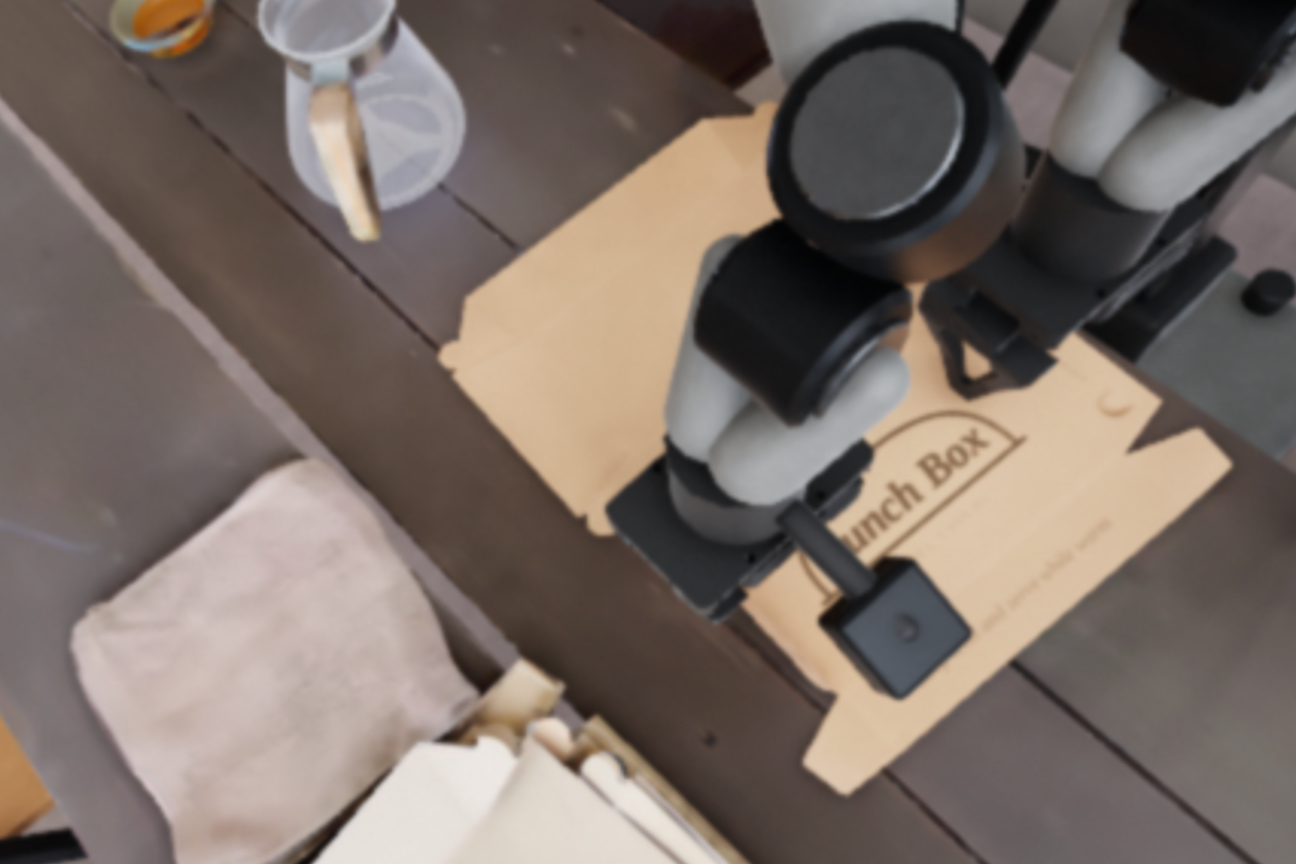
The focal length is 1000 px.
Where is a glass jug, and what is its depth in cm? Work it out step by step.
Location: (342, 13)
Edge pixels: (286, 126), (428, 48)
Apparent size = sqrt((428 - 286)^2 + (126 - 48)^2) = 162 px
Physical size ≈ 10.1 cm
Depth = focal length * physical size / apparent size = 1000 * 10.1 / 162 = 62.3 cm
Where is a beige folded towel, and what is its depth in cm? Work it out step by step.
Location: (278, 643)
Edge pixels: (138, 778), (408, 568)
Apparent size = sqrt((408 - 138)^2 + (778 - 568)^2) = 342 px
Physical size ≈ 18.2 cm
Depth = focal length * physical size / apparent size = 1000 * 18.2 / 342 = 53.2 cm
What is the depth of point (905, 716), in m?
0.49
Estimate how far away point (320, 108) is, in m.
0.55
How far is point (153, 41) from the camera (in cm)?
72.7
